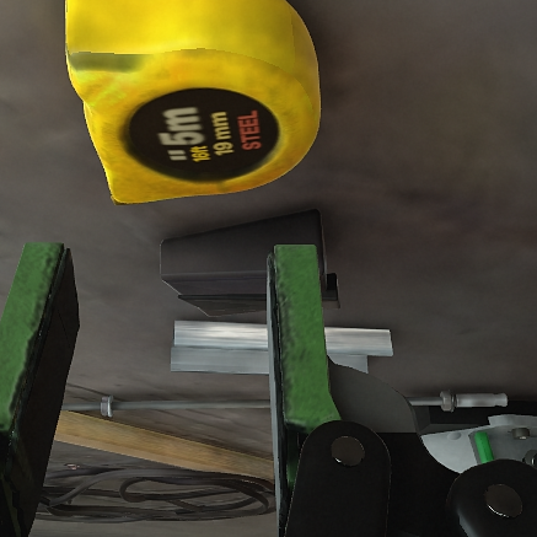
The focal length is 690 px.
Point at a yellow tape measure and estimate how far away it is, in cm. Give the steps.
Location: (202, 85)
Opposite edges: (77, 92), (318, 72)
Size in the image = √((318 − 77)² + (92 − 72)²) = 242 px
Actual size ≈ 6.3 cm
Distance = focal length × actual size / size in the image = 690 × 6.3 / 242 = 18.0 cm
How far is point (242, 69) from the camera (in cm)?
16.6
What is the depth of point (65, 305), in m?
0.122
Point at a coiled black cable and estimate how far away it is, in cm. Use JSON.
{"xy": [95, 515], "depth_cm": 114.2}
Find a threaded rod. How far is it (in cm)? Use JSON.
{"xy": [112, 406], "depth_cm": 52.5}
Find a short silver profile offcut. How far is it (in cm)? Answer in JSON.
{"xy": [218, 338], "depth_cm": 39.0}
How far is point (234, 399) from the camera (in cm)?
52.3
